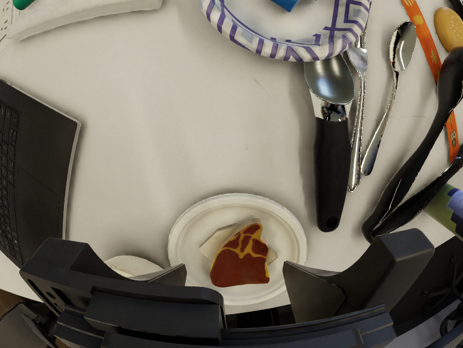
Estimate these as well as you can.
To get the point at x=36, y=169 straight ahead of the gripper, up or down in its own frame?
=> In the tool frame, the vertical direction toward the point at x=36, y=169 is up.
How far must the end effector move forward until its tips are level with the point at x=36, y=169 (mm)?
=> Roughly 74 mm ahead of the tips.
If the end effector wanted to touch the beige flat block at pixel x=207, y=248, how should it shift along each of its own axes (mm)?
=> In the end effector's own frame, reaching the beige flat block at pixel x=207, y=248 takes a move of 27 mm to the left, 37 mm down and 55 mm forward.
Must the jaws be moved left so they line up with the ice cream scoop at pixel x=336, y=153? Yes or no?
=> No.
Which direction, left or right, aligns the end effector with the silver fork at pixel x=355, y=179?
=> That's right.
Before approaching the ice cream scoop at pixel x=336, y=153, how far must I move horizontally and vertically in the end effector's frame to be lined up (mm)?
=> It's 86 mm to the right and 71 mm up.
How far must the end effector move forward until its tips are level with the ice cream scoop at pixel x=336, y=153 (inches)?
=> Something like 2.1 in.
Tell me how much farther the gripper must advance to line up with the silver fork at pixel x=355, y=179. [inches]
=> 2.8 in forward.
